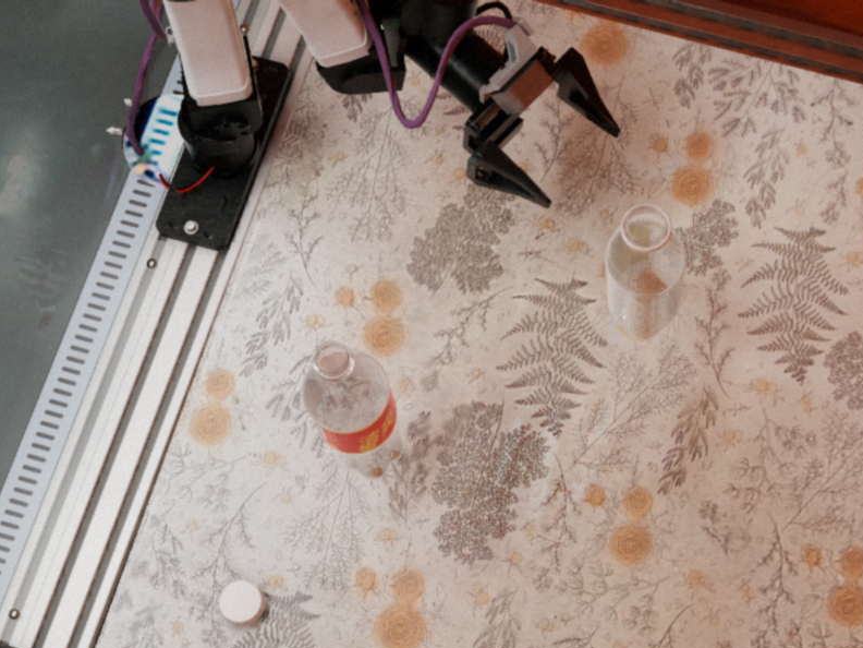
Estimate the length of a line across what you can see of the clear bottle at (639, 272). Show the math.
Physical span: about 7.0 cm
Edges: (606, 272), (685, 272)
Span in pixels = 685 - 606 = 79 px
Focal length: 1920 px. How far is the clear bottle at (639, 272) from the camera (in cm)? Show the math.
Depth = focal length * physical span / span in pixels = 1920 * 7.0 / 79 = 170.1 cm
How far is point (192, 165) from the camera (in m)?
1.82
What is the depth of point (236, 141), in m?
1.74
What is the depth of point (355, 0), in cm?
162.7
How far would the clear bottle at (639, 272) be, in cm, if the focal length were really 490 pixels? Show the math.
Depth = focal length * physical span / span in pixels = 490 * 7.0 / 79 = 43.4 cm
